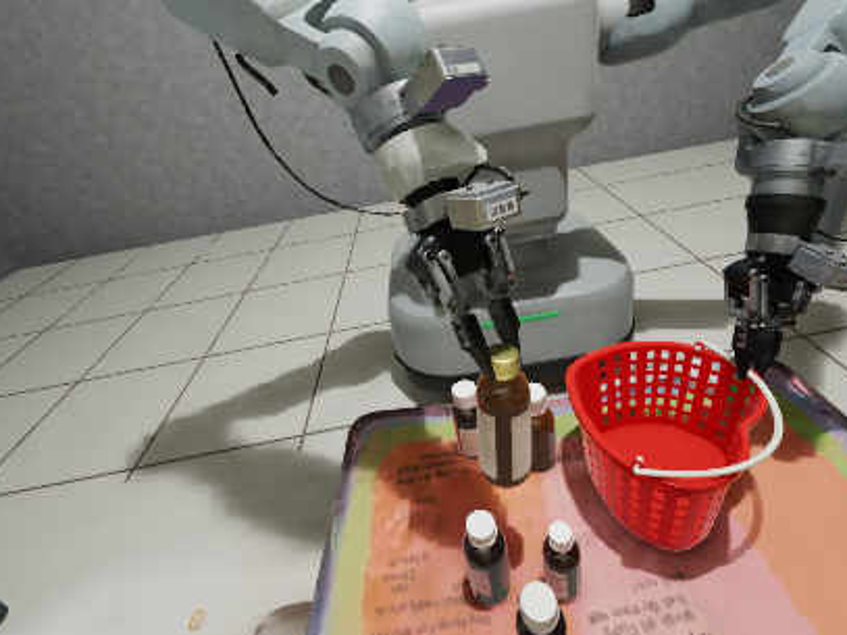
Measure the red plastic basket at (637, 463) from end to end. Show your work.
Real size ≈ 21.7 cm
Edge pixels: (601, 496), (720, 348)
Size in pixels = sqrt((720 - 601)^2 + (496 - 348)^2) = 190 px
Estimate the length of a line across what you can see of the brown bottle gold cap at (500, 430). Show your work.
Real size ≈ 4.7 cm
Edge pixels: (477, 430), (530, 430)
Size in pixels = 530 - 477 = 53 px
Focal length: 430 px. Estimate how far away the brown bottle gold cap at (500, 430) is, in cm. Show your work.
Depth = focal length * real size / size in pixels = 430 * 4.7 / 53 = 38.1 cm
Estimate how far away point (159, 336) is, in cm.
151.7
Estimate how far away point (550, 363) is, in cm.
93.4
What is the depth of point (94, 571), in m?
0.801
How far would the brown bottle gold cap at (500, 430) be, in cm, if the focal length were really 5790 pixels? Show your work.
Depth = focal length * real size / size in pixels = 5790 * 4.7 / 53 = 513.5 cm
